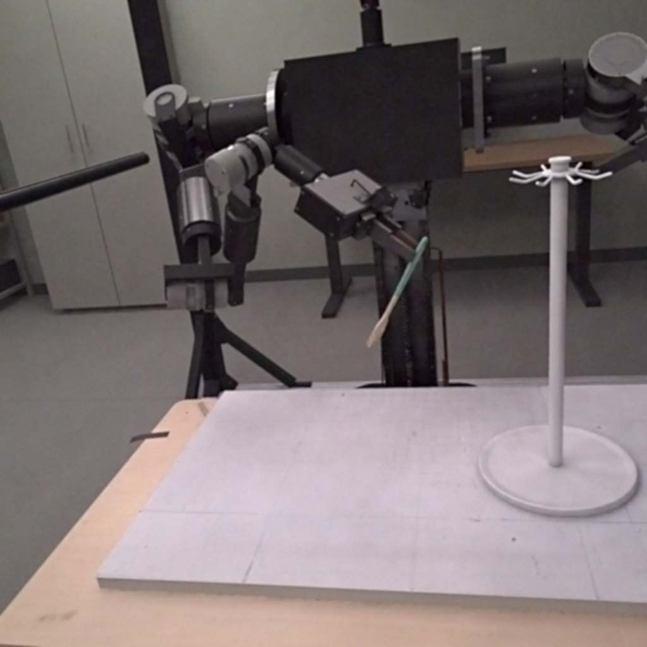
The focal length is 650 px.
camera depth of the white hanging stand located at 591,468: 35 in
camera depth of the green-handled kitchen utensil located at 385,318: 39 in
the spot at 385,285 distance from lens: 66 in
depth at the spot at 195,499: 37 in
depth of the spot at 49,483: 87 in
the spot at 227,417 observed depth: 46 in
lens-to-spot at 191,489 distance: 38 in
